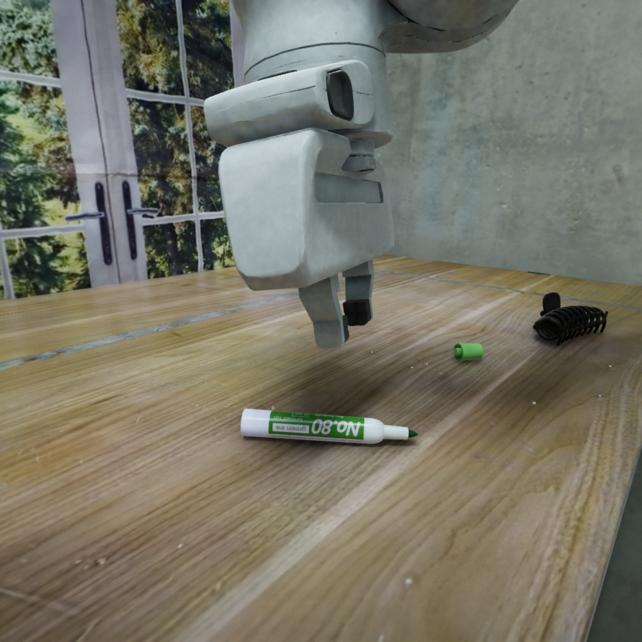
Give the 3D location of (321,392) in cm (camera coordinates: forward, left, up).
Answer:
(39.1, -0.1, -6.0)

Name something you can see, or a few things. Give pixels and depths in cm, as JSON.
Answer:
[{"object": "green marker cap", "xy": [473, 353], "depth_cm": 46.7}]

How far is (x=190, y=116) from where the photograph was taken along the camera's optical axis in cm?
84.5

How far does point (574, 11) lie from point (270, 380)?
0.95 metres

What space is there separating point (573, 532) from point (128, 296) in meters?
0.64

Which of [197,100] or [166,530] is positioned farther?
[197,100]

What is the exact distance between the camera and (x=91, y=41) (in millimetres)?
684

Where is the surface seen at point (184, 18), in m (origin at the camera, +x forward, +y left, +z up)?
(0.801, 0.233, 0.517)

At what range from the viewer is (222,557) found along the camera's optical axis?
216 millimetres

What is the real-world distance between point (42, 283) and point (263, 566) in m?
0.64

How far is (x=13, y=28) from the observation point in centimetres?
60.7

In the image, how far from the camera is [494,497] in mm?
263

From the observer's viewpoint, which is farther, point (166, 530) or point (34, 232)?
point (34, 232)

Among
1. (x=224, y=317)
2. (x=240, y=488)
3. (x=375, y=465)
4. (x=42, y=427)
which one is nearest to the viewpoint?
(x=240, y=488)

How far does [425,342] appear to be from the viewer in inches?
20.78

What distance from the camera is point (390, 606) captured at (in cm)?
19.3

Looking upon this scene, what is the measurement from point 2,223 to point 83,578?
1.974 ft

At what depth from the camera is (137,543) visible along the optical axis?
0.730 ft
